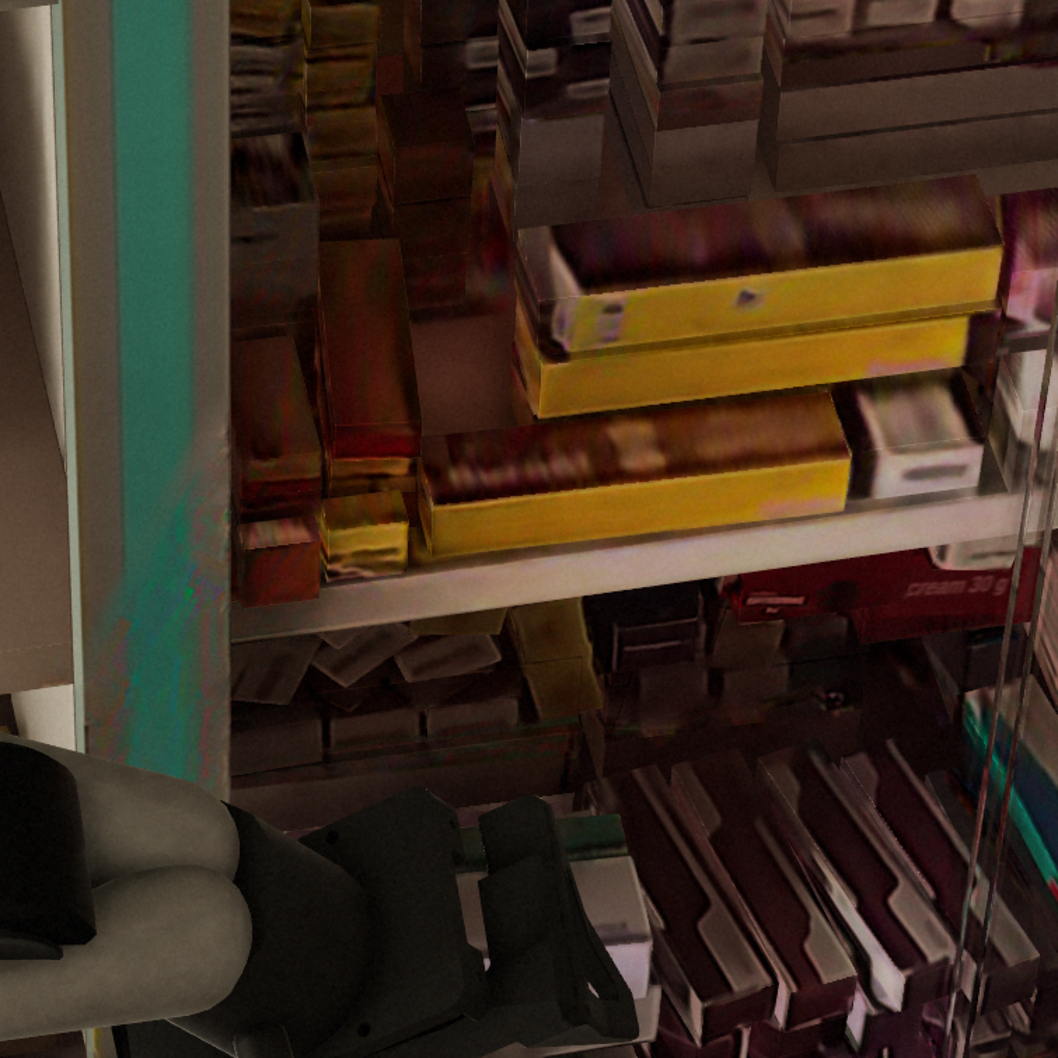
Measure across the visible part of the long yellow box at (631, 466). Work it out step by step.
Actual span: about 3.8 cm
Opposite edges: (626, 413), (639, 533)
Span in pixels = sqrt((639 - 626)^2 + (533 - 413)^2) = 121 px
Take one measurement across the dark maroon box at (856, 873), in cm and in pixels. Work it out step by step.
Actual span: about 3.0 cm
Opposite edges: (824, 895), (893, 850)
Span in pixels = sqrt((893 - 824)^2 + (895 - 850)^2) = 82 px
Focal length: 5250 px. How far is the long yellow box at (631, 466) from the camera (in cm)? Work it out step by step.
Distance = focal length * actual span / span in pixels = 5250 * 3.8 / 121 = 164.9 cm
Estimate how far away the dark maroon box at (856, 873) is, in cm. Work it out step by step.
Distance = focal length * actual span / span in pixels = 5250 * 3.0 / 82 = 192.1 cm
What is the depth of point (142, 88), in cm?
141.4
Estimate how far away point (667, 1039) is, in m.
1.87
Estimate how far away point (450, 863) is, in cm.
135.7
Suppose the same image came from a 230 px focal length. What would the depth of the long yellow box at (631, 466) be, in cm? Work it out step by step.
Distance = focal length * actual span / span in pixels = 230 * 3.8 / 121 = 7.2 cm
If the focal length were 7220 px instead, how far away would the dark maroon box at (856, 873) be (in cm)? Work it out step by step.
Distance = focal length * actual span / span in pixels = 7220 * 3.0 / 82 = 264.1 cm
